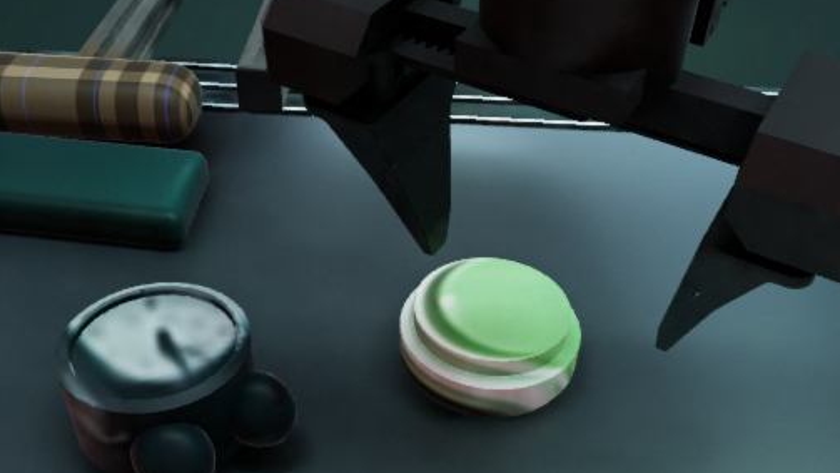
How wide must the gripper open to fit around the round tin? 3.2 inches
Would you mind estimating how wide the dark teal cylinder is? 3.1 inches
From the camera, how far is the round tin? 14.6 inches
